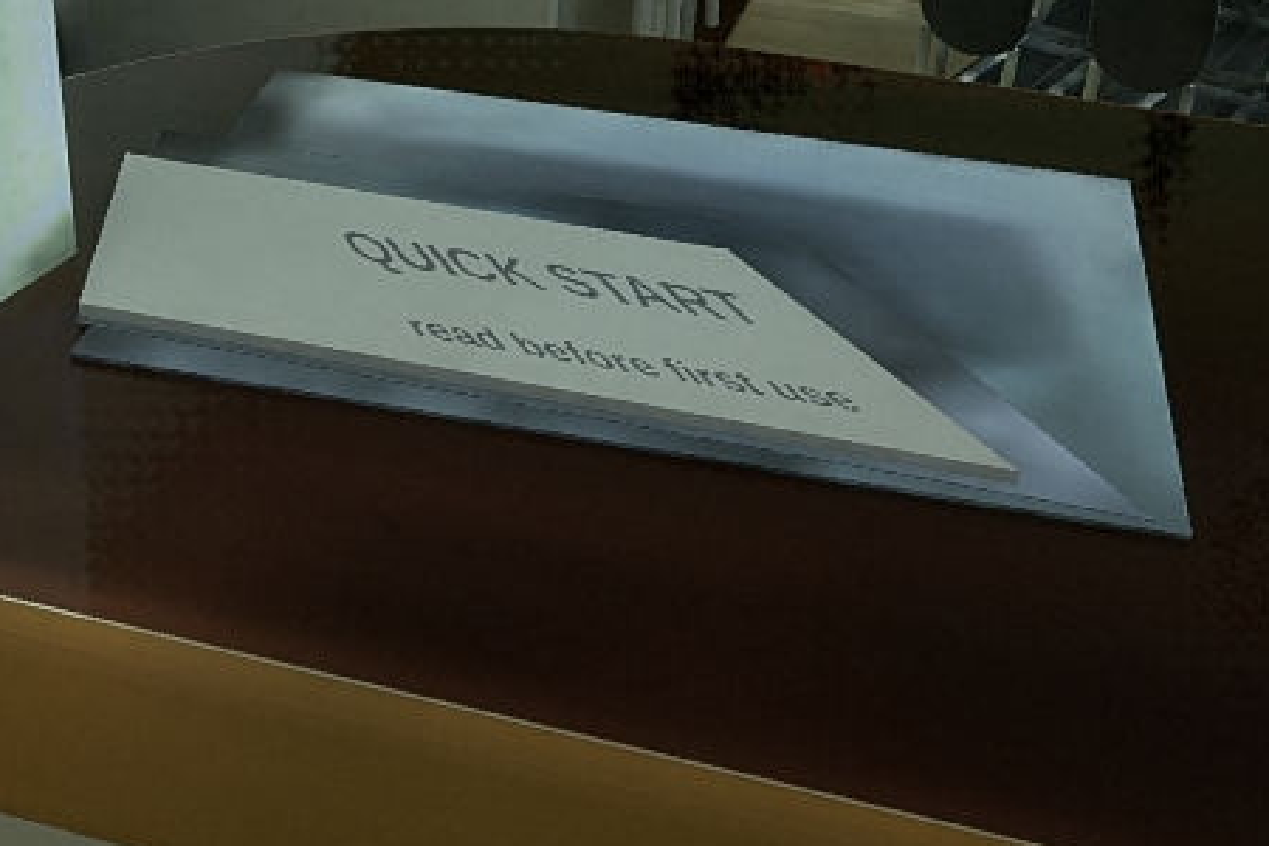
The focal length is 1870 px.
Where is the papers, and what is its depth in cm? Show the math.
Position in the image: (695, 229)
Opposite edges: (116, 190), (1161, 361)
Apparent span = sqrt((1161 - 116)^2 + (361 - 190)^2) = 1059 px
Actual span: about 18.5 cm
Depth = focal length * actual span / apparent span = 1870 * 18.5 / 1059 = 32.7 cm
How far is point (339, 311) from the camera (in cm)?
30.8
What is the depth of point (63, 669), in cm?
24.2
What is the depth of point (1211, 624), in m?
0.25
